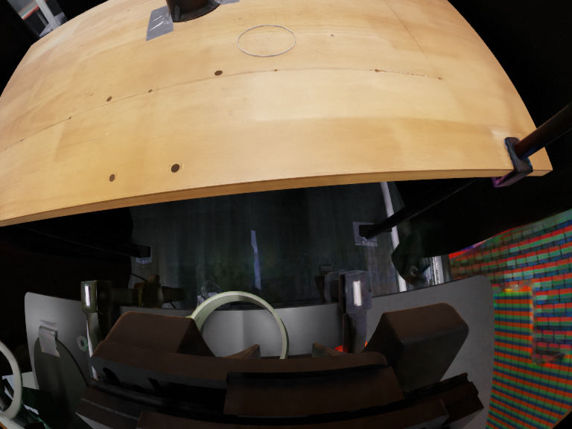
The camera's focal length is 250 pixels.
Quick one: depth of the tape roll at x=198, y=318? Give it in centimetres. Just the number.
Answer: 18.8
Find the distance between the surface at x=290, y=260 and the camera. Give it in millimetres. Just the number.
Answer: 1054
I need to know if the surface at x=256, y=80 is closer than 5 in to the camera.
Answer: no
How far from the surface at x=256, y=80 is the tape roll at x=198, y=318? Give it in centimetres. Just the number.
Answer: 25.4
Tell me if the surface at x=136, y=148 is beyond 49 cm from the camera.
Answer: no
